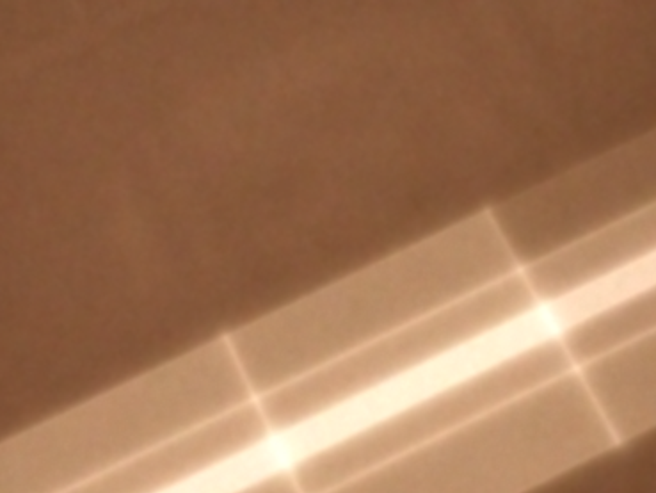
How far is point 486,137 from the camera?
0.24 metres

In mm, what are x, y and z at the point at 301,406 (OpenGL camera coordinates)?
(-5, -30, -220)

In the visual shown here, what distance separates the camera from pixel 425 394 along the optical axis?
220mm

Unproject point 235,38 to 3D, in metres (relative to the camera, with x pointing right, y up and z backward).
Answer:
(-0.019, 0.043, -0.246)

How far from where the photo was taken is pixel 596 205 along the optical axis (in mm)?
231

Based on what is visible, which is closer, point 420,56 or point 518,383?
point 518,383

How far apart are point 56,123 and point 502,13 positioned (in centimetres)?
9.4

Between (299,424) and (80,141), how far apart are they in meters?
0.07

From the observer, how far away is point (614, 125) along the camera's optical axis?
236 millimetres

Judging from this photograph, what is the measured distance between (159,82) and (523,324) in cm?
8.9

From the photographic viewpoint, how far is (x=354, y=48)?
244 millimetres

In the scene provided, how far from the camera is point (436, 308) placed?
0.739 feet

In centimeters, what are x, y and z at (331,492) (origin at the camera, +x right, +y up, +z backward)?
(0.1, -4.5, -21.5)

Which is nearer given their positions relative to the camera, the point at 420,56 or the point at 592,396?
the point at 592,396

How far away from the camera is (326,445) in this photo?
218mm

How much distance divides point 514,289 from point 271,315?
0.154 feet

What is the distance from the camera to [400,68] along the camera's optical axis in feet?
0.80

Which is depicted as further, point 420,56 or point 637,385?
point 420,56

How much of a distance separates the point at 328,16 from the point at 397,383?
79 mm

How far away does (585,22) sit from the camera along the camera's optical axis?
0.24 m

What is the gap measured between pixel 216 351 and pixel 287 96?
0.06 meters
